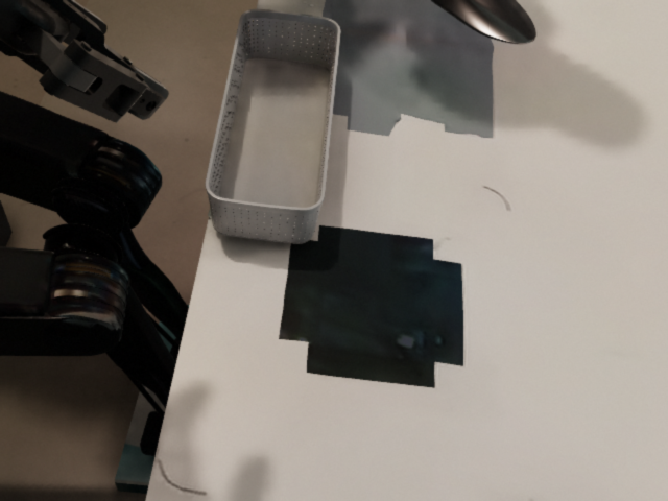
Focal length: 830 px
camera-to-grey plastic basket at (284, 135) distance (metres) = 0.803
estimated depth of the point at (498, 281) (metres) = 0.733
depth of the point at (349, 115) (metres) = 0.830
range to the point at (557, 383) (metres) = 0.681
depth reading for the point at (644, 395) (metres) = 0.682
